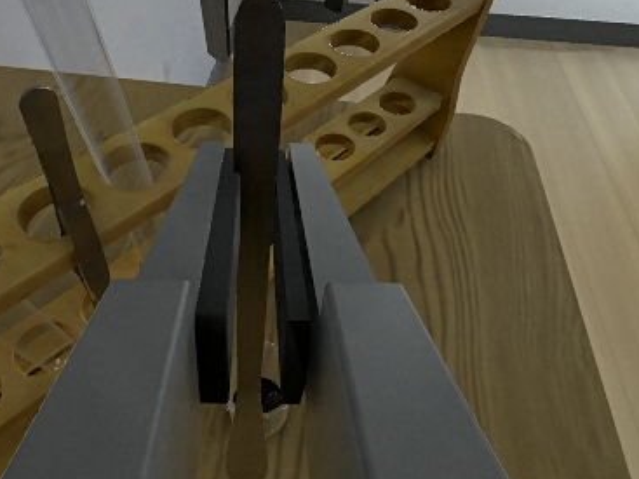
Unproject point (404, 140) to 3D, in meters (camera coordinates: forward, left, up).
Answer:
(0.376, -0.066, 0.082)

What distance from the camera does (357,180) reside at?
13.39 inches

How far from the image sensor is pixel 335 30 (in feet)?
0.831

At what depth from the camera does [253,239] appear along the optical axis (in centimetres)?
7.3

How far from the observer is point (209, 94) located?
0.205 meters

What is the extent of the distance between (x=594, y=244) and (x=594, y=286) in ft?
0.517

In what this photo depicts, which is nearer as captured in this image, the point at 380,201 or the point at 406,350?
the point at 406,350

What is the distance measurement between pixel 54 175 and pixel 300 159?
0.092 metres

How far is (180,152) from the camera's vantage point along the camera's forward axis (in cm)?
18.0

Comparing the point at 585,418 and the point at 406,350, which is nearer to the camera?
the point at 406,350

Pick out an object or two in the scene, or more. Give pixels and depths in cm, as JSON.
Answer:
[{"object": "metal utensil", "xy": [42, 128], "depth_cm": 11.0}, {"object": "metal spatula", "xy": [256, 33], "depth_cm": 5.5}]

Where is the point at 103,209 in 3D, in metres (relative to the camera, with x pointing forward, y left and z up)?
(0.156, 0.084, 0.012)

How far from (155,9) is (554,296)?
1070 millimetres

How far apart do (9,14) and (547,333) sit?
2.303ft

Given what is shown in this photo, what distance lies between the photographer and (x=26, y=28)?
56.5 cm

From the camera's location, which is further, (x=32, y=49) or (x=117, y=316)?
(x=32, y=49)

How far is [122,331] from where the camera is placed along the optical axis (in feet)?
0.095

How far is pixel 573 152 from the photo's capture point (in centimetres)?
165.7
